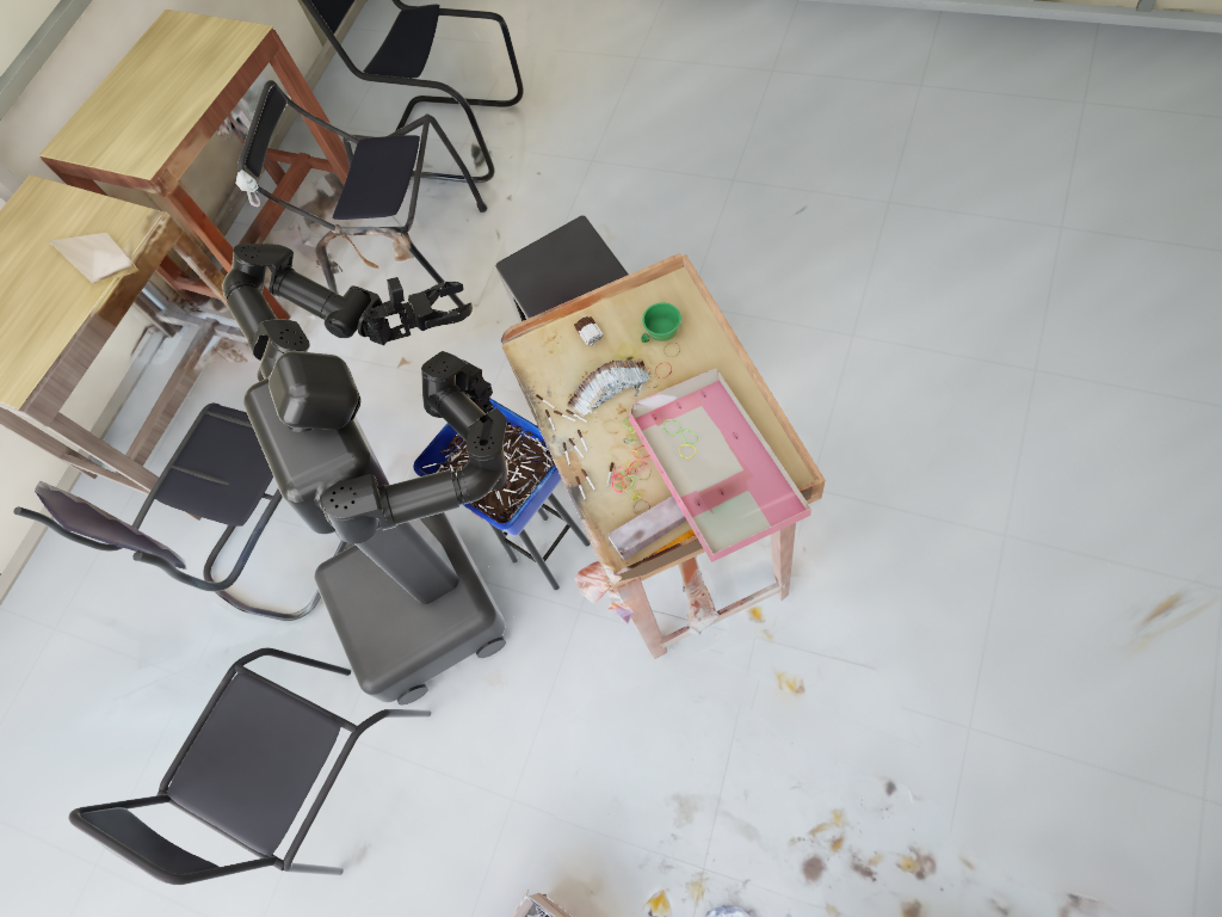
What's nearer the camera in this picture, the pink tray @ x=710, y=492 or the black chair @ x=215, y=468? Answer in a sentence. -> The pink tray is the nearer one.
Could you tell me whether the pink tray @ x=710, y=492 would fit into a gap 0.48 feet wide? Write 1 for yes and 0 for no. -> 0
